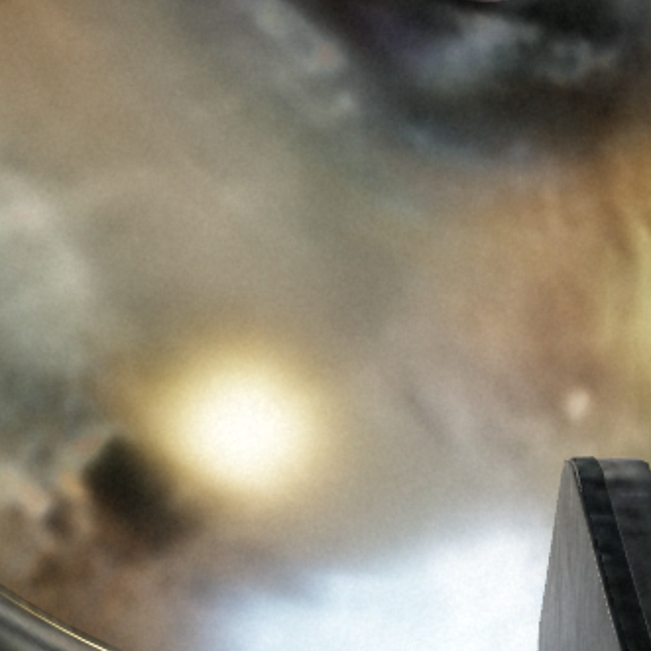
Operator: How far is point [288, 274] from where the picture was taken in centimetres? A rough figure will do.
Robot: 19
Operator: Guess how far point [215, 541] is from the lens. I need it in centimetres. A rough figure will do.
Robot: 19
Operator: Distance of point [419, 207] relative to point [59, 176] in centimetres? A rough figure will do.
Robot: 5
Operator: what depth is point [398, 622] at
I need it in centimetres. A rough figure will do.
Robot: 20
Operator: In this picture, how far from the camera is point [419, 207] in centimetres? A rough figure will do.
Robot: 20
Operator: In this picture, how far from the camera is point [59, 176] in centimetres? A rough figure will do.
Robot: 19
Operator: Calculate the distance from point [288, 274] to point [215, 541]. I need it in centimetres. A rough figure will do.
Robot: 4
